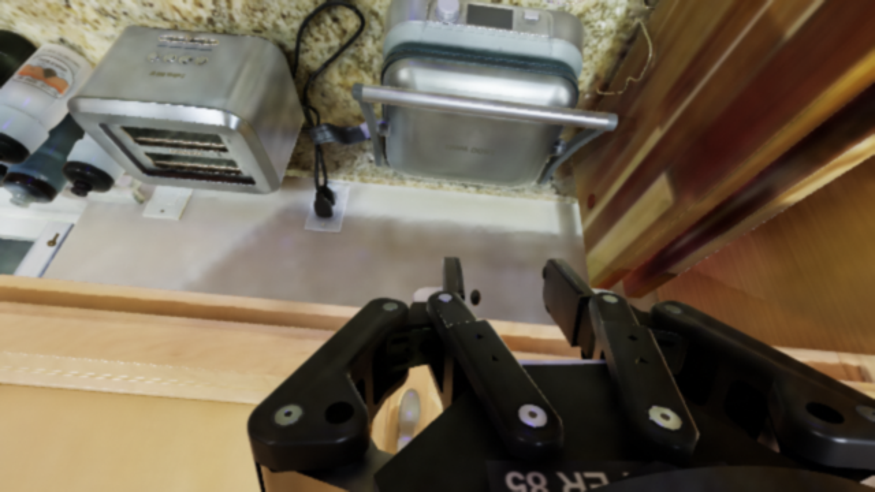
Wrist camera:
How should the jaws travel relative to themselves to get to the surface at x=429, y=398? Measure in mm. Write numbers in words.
Left: thirty-three millimetres, down: one hundred thirty millimetres, forward: sixty-eight millimetres.
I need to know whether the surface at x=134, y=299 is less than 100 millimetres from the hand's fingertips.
Nope.
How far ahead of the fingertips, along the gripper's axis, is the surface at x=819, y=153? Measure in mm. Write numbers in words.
Two hundred millimetres.
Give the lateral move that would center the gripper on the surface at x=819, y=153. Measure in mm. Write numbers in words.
Right: three hundred thirty millimetres.
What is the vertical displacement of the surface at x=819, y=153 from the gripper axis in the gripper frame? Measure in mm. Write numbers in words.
Up: thirty-one millimetres.
